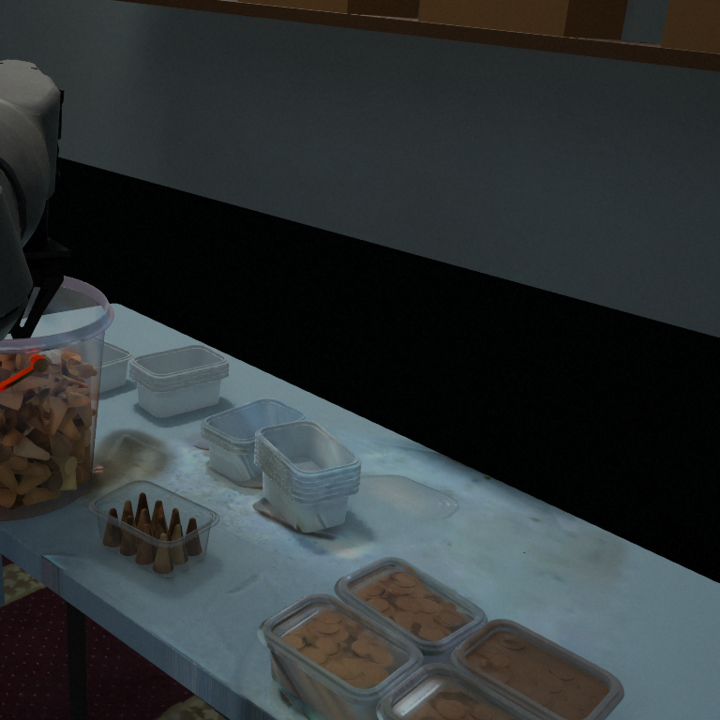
far object pixel column 60, row 342 vs the filled container seen at column 313, row 665:
pixel column 60, row 342
pixel column 60, row 342 to the filled container seen at column 313, row 665 straight line (centimeters):
36.9
camera range to pixel column 340, row 679 (centimeters):
65.6
nearer of pixel column 254, row 404 and pixel column 2, row 247:
pixel column 2, row 247
